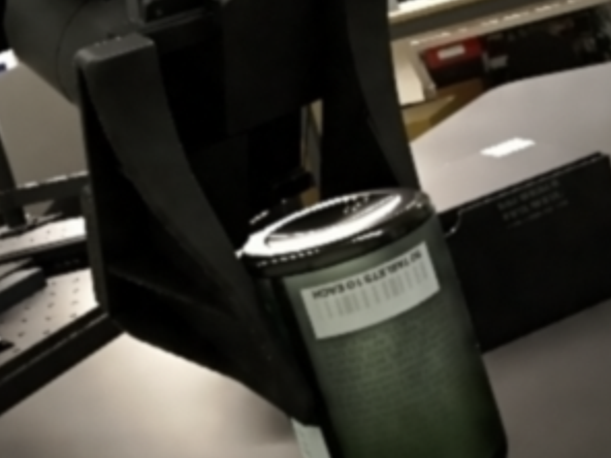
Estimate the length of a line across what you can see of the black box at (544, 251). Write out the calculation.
True span ≈ 7.4 cm
Endpoints: (519, 188), (570, 315)
Span in pixels = √((570 − 519)² + (315 − 188)²) = 137 px
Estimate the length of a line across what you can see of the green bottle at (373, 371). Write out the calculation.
True span ≈ 5.3 cm
Endpoints: (311, 392), (476, 339)
Span in pixels = √((476 − 311)² + (392 − 339)²) = 173 px
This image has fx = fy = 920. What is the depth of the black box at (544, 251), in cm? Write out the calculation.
Distance = focal length × true span ÷ span in pixels = 920 × 7.4 ÷ 137 = 49.7 cm
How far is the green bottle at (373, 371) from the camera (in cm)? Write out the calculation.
Distance = focal length × true span ÷ span in pixels = 920 × 5.3 ÷ 173 = 28.2 cm
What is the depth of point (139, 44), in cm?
26.1
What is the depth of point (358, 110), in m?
0.315
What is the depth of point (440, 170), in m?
0.550
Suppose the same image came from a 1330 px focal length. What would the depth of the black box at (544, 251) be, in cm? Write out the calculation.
Distance = focal length × true span ÷ span in pixels = 1330 × 7.4 ÷ 137 = 71.8 cm
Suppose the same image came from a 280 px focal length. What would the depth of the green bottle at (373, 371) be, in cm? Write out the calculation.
Distance = focal length × true span ÷ span in pixels = 280 × 5.3 ÷ 173 = 8.6 cm
